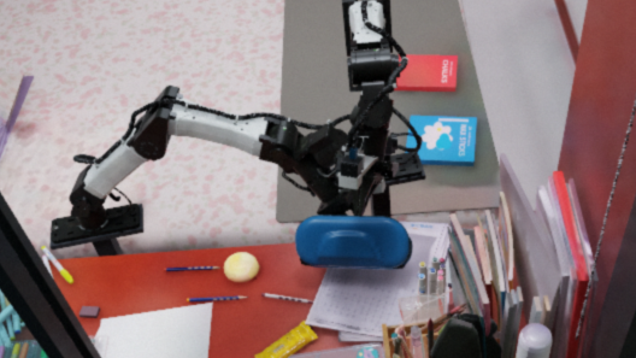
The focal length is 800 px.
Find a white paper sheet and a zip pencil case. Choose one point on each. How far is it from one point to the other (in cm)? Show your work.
White paper sheet: pixel (135, 348), depth ~ 160.5 cm
Zip pencil case: pixel (366, 245), depth ~ 155.4 cm
Gap in the image plane ~ 51.0 cm
Depth gap = 160.5 - 155.4 = 5.1 cm
Total distance = sqrt(gap in the image plane**2 + depth gap**2) = sqrt(51.0**2 + 5.1**2) = 51.3 cm
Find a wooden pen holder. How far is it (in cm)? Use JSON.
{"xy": [453, 344], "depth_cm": 134.4}
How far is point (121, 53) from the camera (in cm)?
276.5
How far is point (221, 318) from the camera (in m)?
1.639
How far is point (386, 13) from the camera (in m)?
1.503
